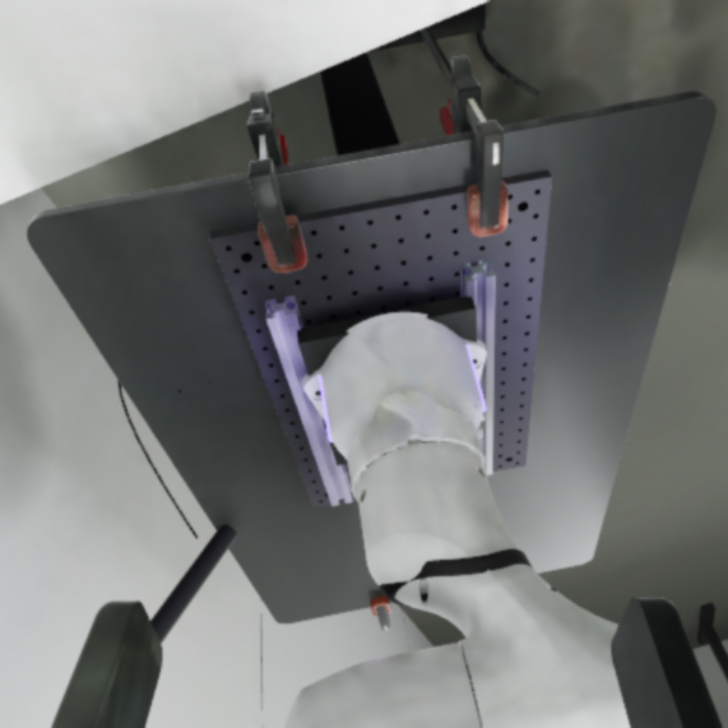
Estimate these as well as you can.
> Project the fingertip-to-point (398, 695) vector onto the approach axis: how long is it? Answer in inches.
3.8
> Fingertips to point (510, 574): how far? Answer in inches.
12.7
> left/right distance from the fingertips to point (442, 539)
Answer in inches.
1.5 right
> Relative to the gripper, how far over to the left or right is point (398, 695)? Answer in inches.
0.2 right
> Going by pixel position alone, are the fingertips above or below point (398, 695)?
above
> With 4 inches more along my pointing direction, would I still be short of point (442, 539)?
yes
